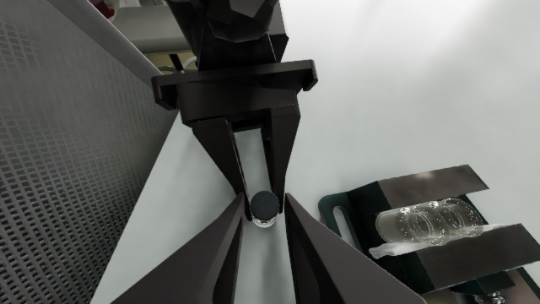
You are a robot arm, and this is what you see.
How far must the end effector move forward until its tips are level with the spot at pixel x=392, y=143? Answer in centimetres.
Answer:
7.7 centimetres
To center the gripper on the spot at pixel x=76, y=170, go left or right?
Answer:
left
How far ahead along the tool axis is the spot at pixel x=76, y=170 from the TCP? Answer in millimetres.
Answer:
28 millimetres
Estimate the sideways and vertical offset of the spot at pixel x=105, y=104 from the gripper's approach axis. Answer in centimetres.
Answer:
left 13.9 centimetres; up 5.3 centimetres
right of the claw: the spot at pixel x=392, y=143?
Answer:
yes
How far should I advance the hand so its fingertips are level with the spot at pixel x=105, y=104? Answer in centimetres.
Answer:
6.7 centimetres
